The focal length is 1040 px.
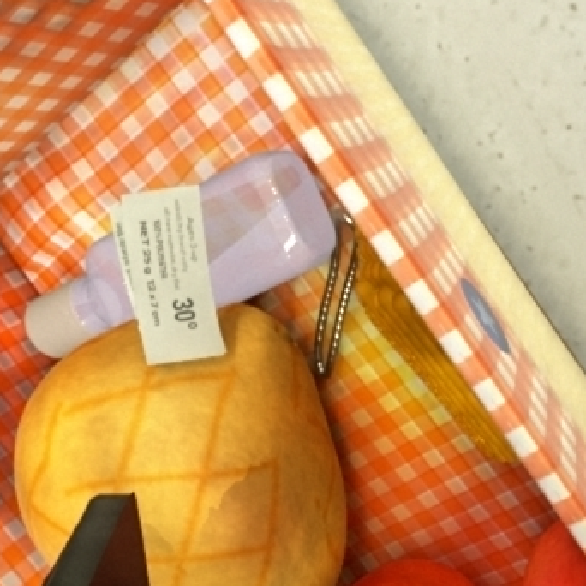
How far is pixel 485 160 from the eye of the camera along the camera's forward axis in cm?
27.2

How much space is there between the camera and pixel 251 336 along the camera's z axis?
10.96 inches

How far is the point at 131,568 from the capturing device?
16.2cm

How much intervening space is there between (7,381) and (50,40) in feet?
0.343

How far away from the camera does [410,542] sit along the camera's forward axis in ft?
1.031

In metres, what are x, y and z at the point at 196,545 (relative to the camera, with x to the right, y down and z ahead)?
(-0.023, 0.061, 0.252)

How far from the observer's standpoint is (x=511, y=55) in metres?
0.260

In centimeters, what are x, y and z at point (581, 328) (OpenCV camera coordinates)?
(7.9, 0.9, 27.6)

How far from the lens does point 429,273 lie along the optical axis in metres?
0.182

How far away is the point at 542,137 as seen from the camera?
264mm

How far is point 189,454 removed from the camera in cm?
25.6

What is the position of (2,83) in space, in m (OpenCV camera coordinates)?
(-0.074, -0.054, 0.284)

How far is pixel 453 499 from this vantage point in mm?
304
